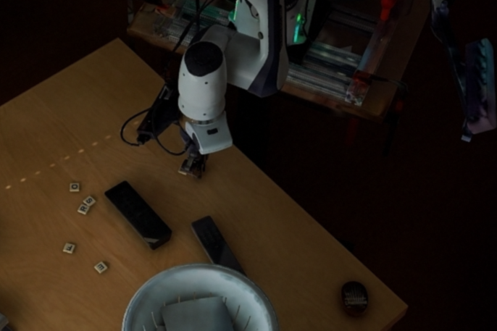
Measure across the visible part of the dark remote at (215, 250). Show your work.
Physical size ≈ 4.5 cm
Edge pixels: (208, 256), (227, 244)
Size in the image = sqrt((227 - 208)^2 + (256 - 244)^2) = 22 px
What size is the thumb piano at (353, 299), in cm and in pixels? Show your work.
Physical size ≈ 7.1 cm
Edge pixels: (353, 281), (353, 317)
Size in the image = 317 - 281 = 36 px
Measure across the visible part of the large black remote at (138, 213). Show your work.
Physical size ≈ 5.6 cm
Edge pixels: (128, 223), (149, 205)
Size in the image = sqrt((149 - 128)^2 + (223 - 205)^2) = 28 px
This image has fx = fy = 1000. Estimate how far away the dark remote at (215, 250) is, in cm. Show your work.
Distance = focal length * physical size / size in the image = 1000 * 4.5 / 22 = 204.5 cm
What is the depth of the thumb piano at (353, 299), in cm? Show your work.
Distance = focal length * physical size / size in the image = 1000 * 7.1 / 36 = 197.2 cm
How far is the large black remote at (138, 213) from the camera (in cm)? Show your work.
Distance = focal length * physical size / size in the image = 1000 * 5.6 / 28 = 200.0 cm
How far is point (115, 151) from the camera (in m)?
2.096
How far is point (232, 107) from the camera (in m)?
3.140
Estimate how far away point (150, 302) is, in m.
1.743
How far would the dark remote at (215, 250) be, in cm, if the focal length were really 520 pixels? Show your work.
Distance = focal length * physical size / size in the image = 520 * 4.5 / 22 = 106.4 cm
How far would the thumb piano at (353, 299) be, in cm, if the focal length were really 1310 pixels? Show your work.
Distance = focal length * physical size / size in the image = 1310 * 7.1 / 36 = 258.4 cm
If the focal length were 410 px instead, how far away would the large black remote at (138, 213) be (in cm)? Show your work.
Distance = focal length * physical size / size in the image = 410 * 5.6 / 28 = 82.0 cm
